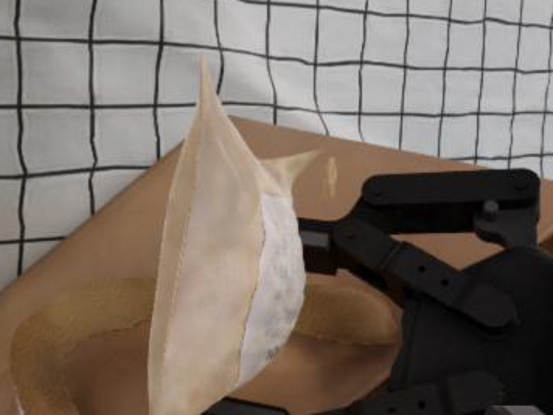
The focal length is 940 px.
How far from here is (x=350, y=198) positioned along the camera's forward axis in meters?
0.512

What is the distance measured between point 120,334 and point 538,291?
0.758 feet

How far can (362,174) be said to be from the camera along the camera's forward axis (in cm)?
52.8

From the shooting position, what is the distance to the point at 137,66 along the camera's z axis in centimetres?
58.6

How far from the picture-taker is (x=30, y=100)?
540 mm

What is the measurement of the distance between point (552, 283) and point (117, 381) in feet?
0.703

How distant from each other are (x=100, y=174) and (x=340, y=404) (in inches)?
10.44

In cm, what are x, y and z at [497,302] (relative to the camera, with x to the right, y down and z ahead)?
(6.8, 3.0, 29.8)

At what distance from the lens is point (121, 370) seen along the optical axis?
0.440 meters

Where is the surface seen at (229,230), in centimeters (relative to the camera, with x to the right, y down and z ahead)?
(-1.2, 0.6, 23.6)

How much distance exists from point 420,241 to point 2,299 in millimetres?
242

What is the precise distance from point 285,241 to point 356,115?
1.555 feet

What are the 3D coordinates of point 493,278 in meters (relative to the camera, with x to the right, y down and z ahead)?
(0.070, 0.023, 0.311)

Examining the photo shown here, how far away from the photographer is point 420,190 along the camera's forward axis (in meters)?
0.331

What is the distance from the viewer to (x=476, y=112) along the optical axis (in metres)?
0.818

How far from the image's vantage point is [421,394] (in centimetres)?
29.2

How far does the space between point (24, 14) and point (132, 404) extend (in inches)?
9.61

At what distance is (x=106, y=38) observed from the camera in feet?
1.870
